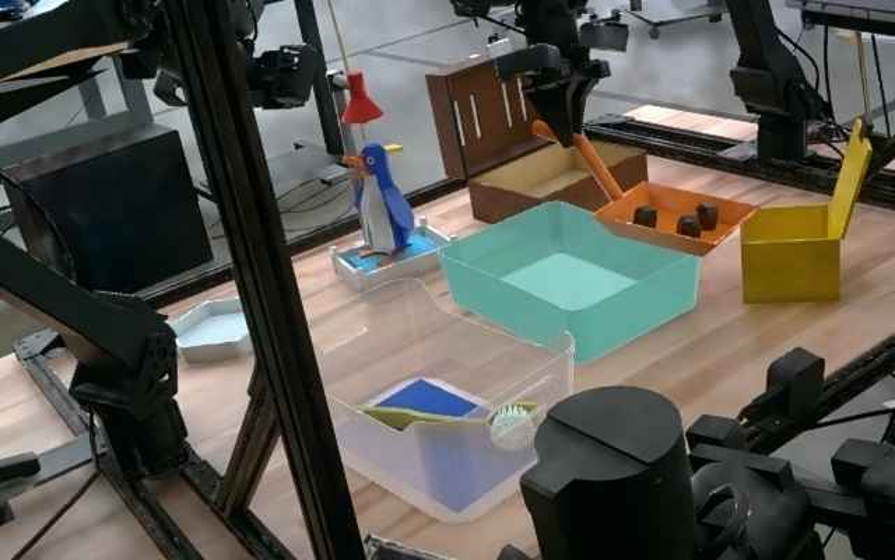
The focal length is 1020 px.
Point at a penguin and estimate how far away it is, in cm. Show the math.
Location: (386, 224)
Opposite edges: (370, 142), (392, 260)
Size in pixels = sqrt((392 - 370)^2 + (260 - 142)^2) = 120 px
Physical size: about 15.0 cm
Depth = focal length * physical size / size in pixels = 1020 * 15.0 / 120 = 127.5 cm
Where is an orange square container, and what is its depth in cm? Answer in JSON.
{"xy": [641, 195], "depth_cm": 111.4}
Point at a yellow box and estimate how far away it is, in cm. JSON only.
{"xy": [810, 244], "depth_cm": 103.2}
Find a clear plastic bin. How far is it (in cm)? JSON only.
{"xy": [450, 346], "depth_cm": 99.8}
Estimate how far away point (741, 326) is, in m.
1.04
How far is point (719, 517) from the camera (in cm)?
43.8
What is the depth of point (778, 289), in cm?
106.1
